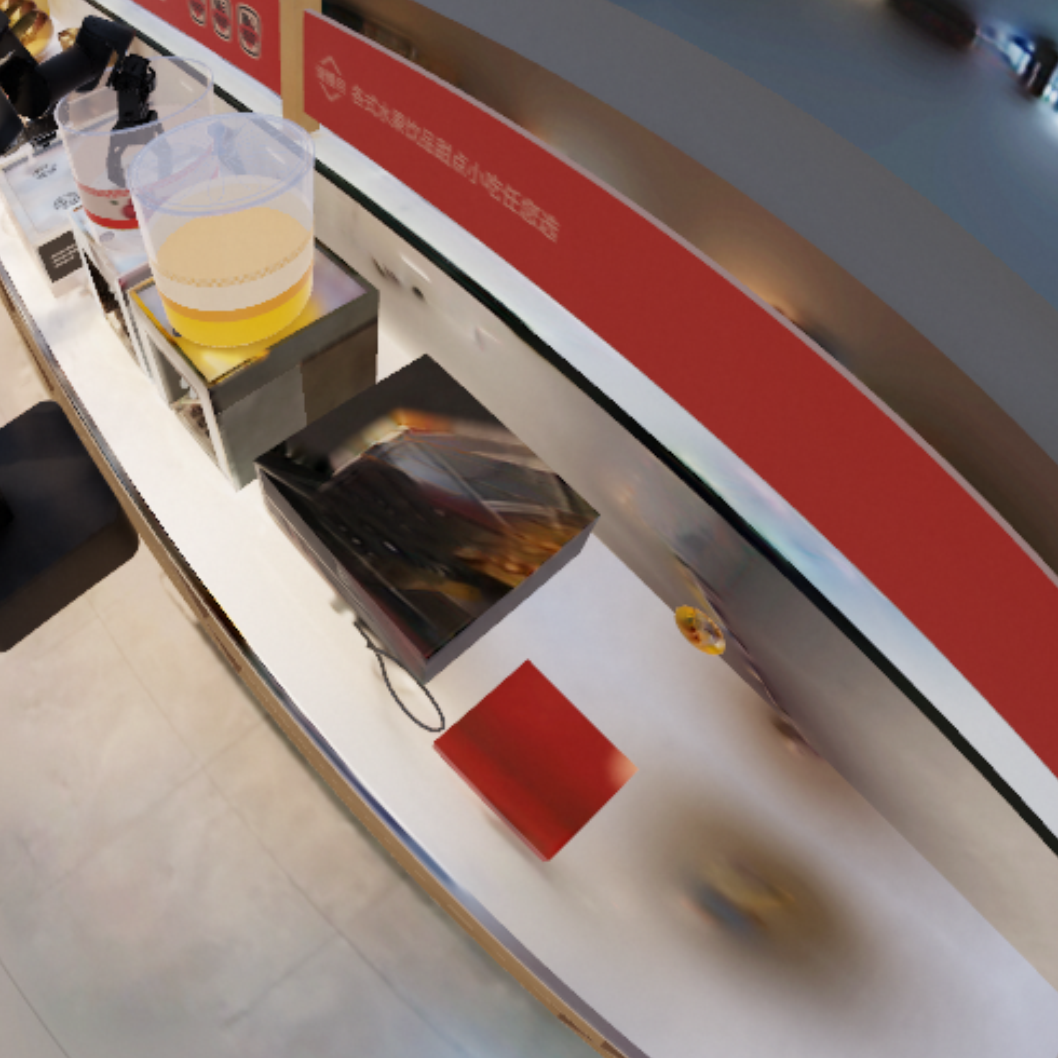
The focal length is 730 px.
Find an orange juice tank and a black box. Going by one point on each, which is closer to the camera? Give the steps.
Orange juice tank: at (229, 290), depth ≈ 101.4 cm
Black box: at (422, 478), depth ≈ 120.7 cm
Compare the depths: 101.4 < 120.7
Closer to the camera: orange juice tank
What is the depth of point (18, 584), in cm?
167.7
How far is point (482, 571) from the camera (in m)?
1.14
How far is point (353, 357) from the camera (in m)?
1.33
